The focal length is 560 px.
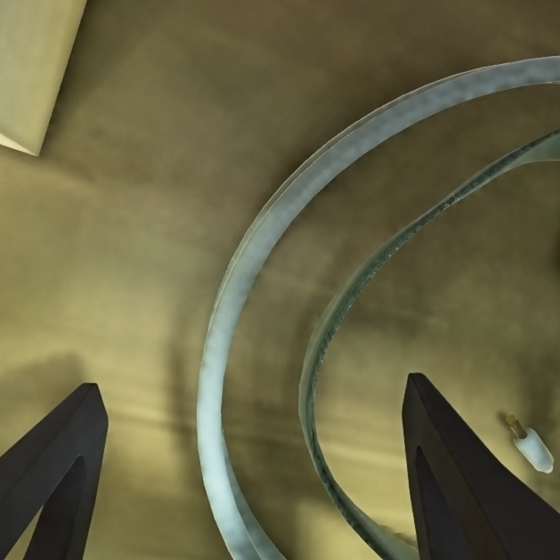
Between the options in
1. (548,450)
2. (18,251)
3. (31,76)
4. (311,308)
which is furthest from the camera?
(548,450)

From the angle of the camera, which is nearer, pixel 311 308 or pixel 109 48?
pixel 109 48

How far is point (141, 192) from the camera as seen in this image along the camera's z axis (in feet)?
0.50

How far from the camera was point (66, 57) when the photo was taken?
0.14 m

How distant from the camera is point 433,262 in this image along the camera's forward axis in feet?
0.58

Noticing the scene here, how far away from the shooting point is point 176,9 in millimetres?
151

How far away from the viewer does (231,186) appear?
0.522 ft

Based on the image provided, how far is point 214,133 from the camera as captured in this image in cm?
15.7

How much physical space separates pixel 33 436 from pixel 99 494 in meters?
0.07

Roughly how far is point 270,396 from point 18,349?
71 millimetres

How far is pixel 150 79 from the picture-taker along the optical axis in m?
0.15

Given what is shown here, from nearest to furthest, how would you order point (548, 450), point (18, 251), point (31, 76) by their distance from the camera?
point (31, 76), point (18, 251), point (548, 450)

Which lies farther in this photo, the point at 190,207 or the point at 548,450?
the point at 548,450

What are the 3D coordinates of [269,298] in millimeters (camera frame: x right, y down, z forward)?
(-3, 5, 165)

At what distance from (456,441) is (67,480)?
0.253ft

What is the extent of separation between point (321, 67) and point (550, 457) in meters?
0.15

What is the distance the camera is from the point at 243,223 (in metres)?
0.16

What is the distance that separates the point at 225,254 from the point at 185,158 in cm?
2.9

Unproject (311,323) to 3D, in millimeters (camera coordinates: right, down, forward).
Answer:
(9, 13, 169)

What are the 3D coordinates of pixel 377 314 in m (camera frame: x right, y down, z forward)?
(0.031, 0.011, 0.174)

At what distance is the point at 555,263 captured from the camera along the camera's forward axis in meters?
0.19

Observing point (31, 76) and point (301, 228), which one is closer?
point (31, 76)
